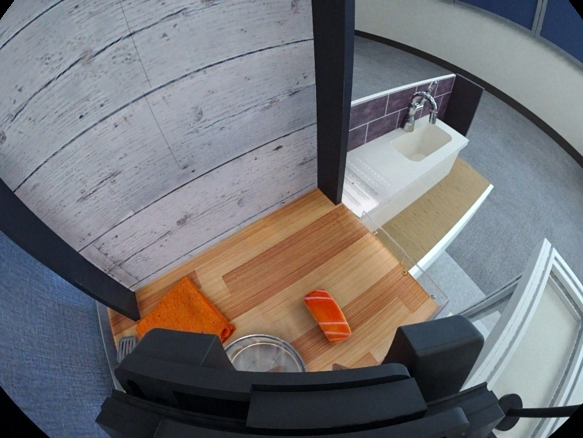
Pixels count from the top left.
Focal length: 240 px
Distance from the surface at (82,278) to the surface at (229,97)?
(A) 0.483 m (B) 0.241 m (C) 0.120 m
B
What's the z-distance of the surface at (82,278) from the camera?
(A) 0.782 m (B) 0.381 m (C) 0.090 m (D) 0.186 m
D
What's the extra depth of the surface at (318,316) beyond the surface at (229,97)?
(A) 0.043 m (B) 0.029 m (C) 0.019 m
A
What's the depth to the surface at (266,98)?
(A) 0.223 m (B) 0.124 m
A
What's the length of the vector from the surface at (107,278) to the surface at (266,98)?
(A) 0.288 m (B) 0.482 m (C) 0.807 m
A
